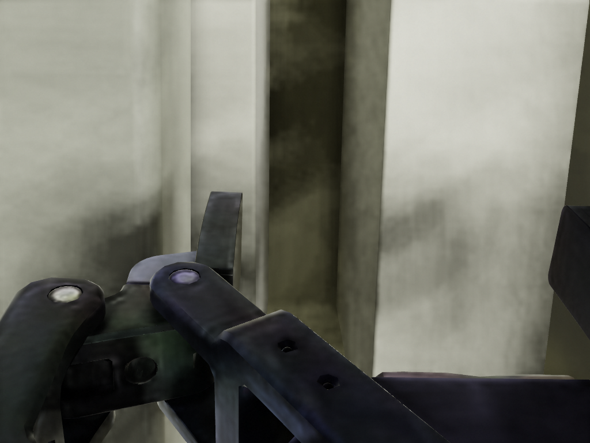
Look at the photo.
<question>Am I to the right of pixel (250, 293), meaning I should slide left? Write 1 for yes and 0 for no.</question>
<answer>1</answer>
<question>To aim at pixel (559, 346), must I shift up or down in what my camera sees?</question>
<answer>Down.</answer>
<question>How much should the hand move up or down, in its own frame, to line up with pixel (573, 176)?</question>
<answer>Down: 0.031 m.</answer>
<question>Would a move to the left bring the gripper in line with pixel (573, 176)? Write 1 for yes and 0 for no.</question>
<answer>0</answer>
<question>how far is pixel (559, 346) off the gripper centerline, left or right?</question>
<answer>Right: 0.093 m.</answer>
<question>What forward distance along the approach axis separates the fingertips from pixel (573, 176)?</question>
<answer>0.107 m.</answer>
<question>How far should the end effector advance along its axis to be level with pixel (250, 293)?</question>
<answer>0.048 m.</answer>
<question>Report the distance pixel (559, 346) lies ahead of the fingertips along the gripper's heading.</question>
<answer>0.087 m.</answer>
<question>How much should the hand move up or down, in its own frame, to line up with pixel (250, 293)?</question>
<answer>Down: 0.051 m.</answer>
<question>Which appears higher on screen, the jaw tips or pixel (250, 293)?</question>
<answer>The jaw tips.</answer>
